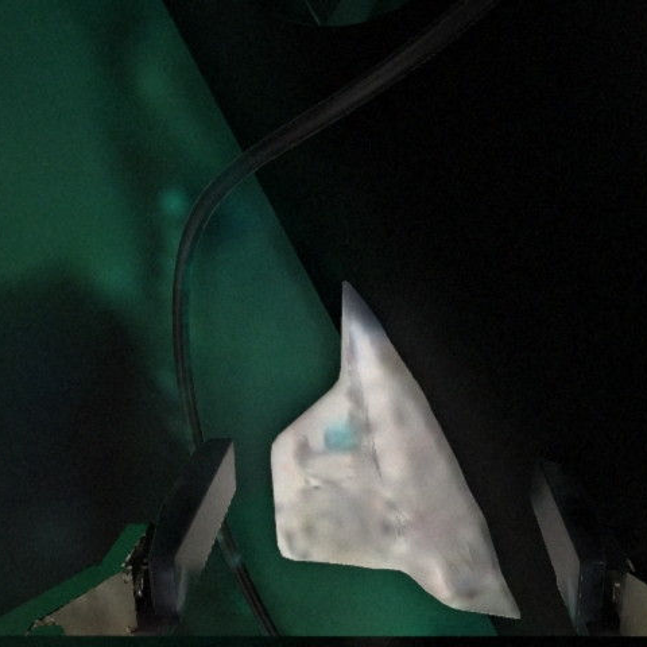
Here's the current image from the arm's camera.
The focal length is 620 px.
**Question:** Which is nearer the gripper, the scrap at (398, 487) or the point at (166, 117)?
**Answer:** the scrap at (398, 487)

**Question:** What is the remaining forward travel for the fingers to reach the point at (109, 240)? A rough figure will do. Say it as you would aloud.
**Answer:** three centimetres

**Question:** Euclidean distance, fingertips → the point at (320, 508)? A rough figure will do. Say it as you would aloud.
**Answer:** five centimetres

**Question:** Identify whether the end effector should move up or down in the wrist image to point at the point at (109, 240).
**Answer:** up

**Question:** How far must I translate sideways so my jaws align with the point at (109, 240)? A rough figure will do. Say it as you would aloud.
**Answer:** nine centimetres left

